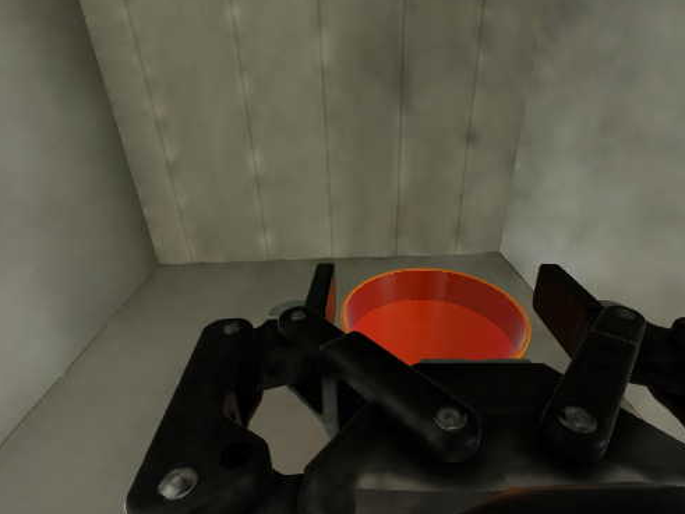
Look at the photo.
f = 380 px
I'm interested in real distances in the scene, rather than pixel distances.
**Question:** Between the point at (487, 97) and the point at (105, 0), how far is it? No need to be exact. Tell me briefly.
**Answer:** Roughly 30 centimeters in a straight line.

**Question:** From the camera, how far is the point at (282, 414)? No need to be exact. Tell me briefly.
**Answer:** 22 centimeters or so.

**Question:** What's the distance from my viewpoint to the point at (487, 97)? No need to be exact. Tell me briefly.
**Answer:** About 33 centimeters.

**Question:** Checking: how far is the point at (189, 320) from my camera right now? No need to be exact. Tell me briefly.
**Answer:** Roughly 30 centimeters.

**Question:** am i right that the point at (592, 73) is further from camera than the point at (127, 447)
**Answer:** yes

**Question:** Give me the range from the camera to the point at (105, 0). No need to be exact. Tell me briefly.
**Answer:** The point at (105, 0) sits about 30 centimeters away.

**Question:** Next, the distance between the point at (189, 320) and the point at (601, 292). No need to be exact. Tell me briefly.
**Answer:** 30 centimeters or so.

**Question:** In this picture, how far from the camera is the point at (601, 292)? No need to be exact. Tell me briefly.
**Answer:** I'd say 23 centimeters.

